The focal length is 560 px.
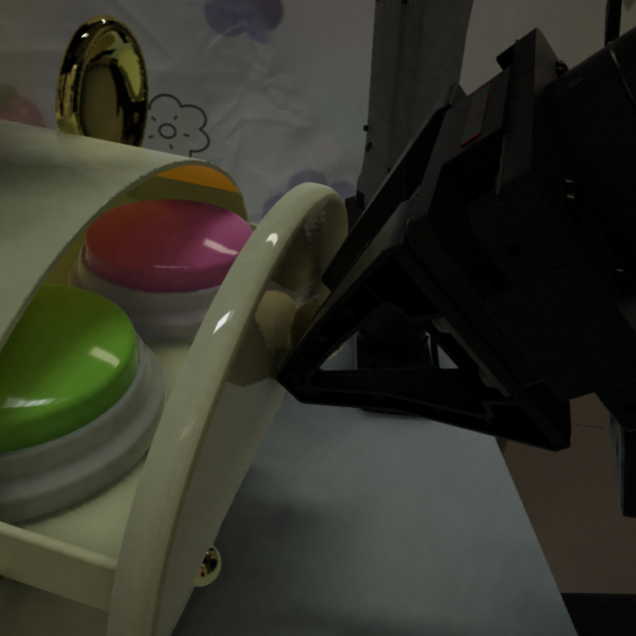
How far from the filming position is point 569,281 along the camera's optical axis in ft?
0.322

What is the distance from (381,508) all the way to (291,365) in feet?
0.818

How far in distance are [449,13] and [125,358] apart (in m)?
0.306

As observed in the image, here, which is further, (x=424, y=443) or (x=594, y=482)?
(x=594, y=482)

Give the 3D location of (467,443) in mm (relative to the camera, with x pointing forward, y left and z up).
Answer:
(447, -120, -101)

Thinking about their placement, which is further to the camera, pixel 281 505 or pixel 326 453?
pixel 326 453

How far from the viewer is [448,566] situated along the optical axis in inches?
13.92

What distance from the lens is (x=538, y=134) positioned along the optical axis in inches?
4.18

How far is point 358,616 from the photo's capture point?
321 mm

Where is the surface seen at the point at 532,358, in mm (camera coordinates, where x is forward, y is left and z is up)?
(112, -43, -8)

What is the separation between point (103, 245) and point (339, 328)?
0.373 feet

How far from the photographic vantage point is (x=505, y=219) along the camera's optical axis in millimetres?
95

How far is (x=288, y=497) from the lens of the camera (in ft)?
1.261

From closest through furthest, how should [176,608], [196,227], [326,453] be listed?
[176,608], [196,227], [326,453]

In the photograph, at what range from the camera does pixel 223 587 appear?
0.327 m

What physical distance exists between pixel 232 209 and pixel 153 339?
0.295ft

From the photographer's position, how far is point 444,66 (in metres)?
0.368

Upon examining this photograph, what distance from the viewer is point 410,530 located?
0.373 meters

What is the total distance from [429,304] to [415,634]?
0.269 metres

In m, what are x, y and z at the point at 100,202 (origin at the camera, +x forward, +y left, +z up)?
(0.159, 0.062, 0.033)

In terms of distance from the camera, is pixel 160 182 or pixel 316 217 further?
pixel 160 182

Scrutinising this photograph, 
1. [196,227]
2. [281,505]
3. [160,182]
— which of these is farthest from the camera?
[281,505]

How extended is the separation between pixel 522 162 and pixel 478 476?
365 mm
